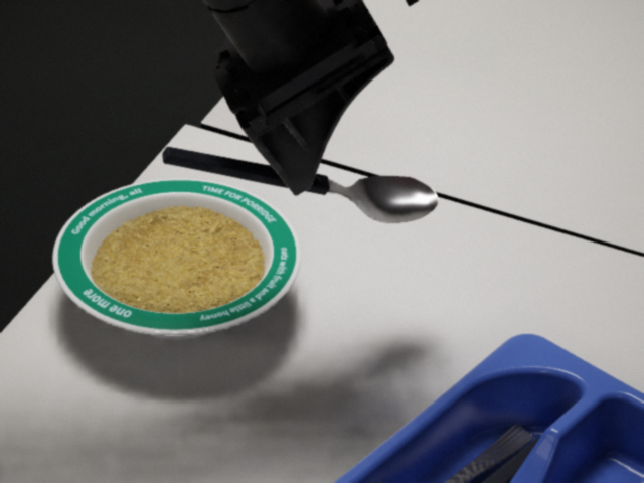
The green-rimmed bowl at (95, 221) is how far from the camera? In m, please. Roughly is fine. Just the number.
1.4
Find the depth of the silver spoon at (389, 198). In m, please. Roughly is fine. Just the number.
1.4
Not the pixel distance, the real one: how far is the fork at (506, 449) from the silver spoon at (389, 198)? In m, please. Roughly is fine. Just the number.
0.2
